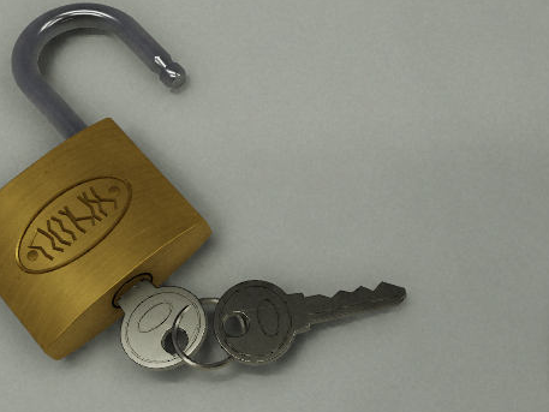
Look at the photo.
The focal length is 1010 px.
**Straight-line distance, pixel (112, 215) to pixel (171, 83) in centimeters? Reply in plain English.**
I get 3.5 cm.

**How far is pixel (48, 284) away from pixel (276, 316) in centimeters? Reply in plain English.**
About 4.1 cm.

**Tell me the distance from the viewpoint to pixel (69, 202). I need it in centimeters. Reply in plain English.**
Roughly 19.5 cm from the viewpoint.

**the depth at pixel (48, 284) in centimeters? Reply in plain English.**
I'd say 18.9 cm.

